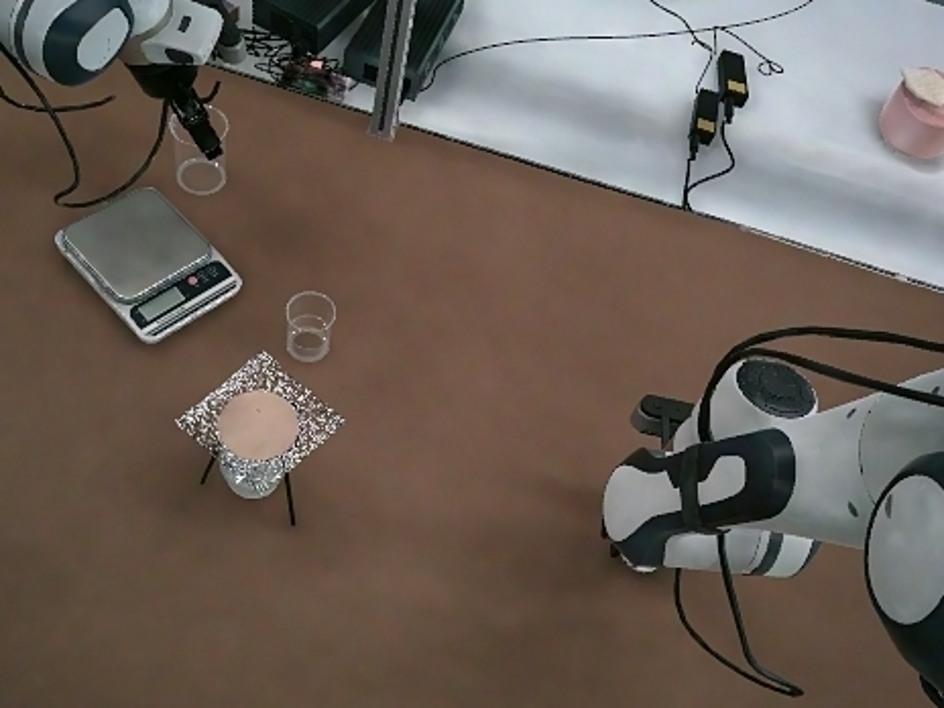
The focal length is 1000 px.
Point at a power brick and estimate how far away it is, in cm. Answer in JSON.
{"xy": [702, 110], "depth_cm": 156.5}
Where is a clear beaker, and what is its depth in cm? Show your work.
Pixel: (320, 314)
Edges: (311, 291), (311, 361)
Apparent size = 361 − 291 = 70 px
Real size ≈ 8.6 cm
Distance from the camera = focal length × real size ÷ apparent size = 1000 × 8.6 ÷ 70 = 122.9 cm
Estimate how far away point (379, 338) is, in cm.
125.6
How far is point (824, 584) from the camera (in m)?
1.16
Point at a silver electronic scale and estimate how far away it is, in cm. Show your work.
Pixel: (157, 275)
Edges: (105, 300), (189, 224)
Apparent size = √((189 − 105)² + (300 − 224)²) = 113 px
Real size ≈ 14.5 cm
Distance from the camera = focal length × real size ÷ apparent size = 1000 × 14.5 ÷ 113 = 128.3 cm
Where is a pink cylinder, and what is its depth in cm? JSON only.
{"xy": [942, 114], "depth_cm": 157.1}
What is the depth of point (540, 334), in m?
1.30
